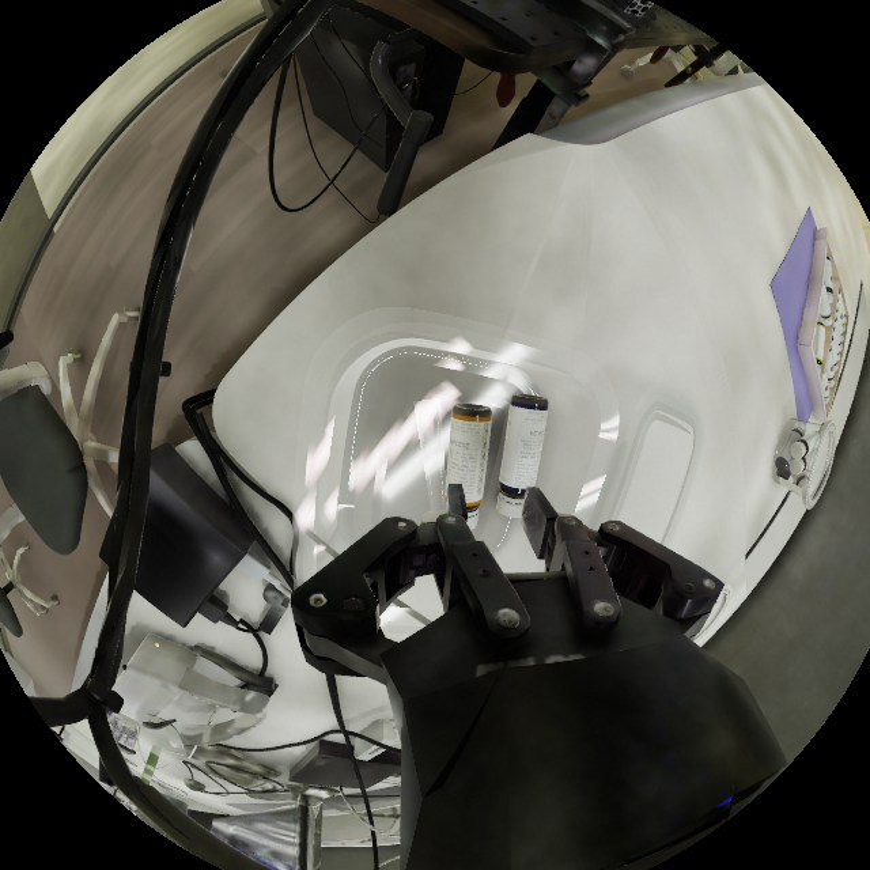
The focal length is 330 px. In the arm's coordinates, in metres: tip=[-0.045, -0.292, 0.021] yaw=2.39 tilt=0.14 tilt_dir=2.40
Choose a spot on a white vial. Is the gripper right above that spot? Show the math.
White vial: pixel (466, 466)
Where the gripper would land: (477, 481)
Error right in the image ≈ -0.007 m
Error up in the image ≈ 0.009 m
Image right, in the arm's axes = (cos(yaw), sin(yaw)) = (cos(2.39), sin(2.39)) = (-0.731, 0.683)
Image up, in the arm's axes = (-sin(yaw), cos(yaw)) = (-0.683, -0.731)
Move = error right · image right + error up · image up = -0.007 · (-0.731, 0.683) + 0.009 · (-0.683, -0.731) = (-0.001, -0.011) m
New position = tip + move = (-0.045, -0.292) + (-0.001, -0.011) = (-0.046, -0.303) m
Length of the move = √((-0.001)² + (-0.011)²) = 0.011 m
Lined up (within 0.02 m)? 0.011 < 0.02, so yes
